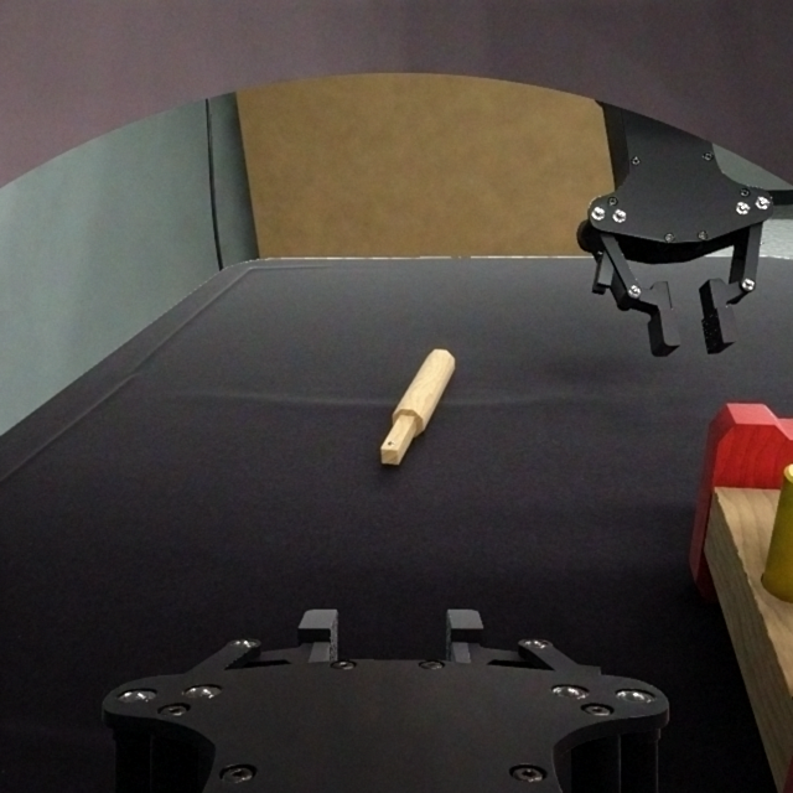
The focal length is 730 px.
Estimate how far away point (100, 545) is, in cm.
35.9
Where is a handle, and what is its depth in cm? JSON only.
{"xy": [407, 428], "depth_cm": 41.7}
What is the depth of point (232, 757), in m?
0.095
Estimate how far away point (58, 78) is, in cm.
1.6
